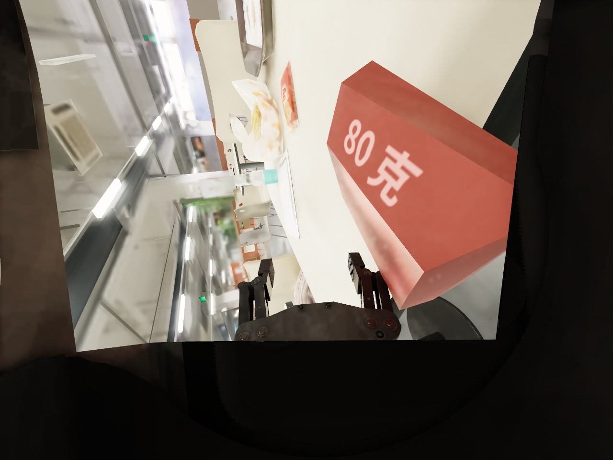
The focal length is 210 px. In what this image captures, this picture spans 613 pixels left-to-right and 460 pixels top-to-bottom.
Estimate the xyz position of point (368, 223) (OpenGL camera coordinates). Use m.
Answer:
(0.036, 0.004, -0.122)

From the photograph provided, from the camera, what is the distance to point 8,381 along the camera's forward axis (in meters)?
0.010

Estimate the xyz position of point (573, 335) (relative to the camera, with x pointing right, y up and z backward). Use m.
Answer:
(0.015, -0.006, -0.012)

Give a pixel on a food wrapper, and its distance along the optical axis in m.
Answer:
(263, 151), 0.425 m

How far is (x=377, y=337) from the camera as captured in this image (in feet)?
0.353

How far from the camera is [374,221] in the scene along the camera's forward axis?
107 mm

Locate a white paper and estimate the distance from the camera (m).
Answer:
(285, 190), 0.466 m

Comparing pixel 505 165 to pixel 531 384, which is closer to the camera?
pixel 531 384

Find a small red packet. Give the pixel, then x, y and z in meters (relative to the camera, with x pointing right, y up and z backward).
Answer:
(286, 84), at (-0.030, 0.218, -0.317)

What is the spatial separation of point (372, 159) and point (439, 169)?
32mm

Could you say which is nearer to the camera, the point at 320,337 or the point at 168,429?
the point at 168,429

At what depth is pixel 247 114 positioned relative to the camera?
2.607 ft

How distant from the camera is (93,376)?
12 mm

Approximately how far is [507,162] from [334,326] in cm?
10.0

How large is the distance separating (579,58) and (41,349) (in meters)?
0.033

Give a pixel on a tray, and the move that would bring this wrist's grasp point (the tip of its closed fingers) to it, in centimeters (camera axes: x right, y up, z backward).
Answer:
[254, 54], offset (-12.1, 41.9, -29.2)

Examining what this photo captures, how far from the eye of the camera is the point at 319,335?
0.112 meters

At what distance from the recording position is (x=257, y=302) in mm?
137

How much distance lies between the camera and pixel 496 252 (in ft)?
0.218

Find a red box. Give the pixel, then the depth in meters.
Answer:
(391, 157), 0.087 meters

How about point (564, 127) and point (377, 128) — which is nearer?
point (564, 127)

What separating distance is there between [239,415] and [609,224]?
0.096 ft
